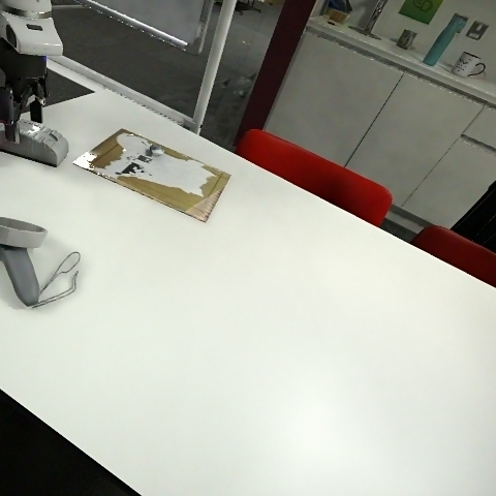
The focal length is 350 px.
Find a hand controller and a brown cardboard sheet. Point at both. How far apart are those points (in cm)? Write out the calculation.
Hand controller: pixel (13, 236), depth ~ 46.4 cm
Brown cardboard sheet: pixel (168, 175), depth ~ 77.2 cm
Difference across the image ~ 22.6 cm
Depth difference = 77.2 - 46.4 = 30.8 cm
Total distance = sqrt(difference across the image**2 + depth difference**2) = sqrt(22.6**2 + 30.8**2) = 38.2 cm
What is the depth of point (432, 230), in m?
0.90
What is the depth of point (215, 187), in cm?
78.7
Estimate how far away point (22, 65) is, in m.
0.56
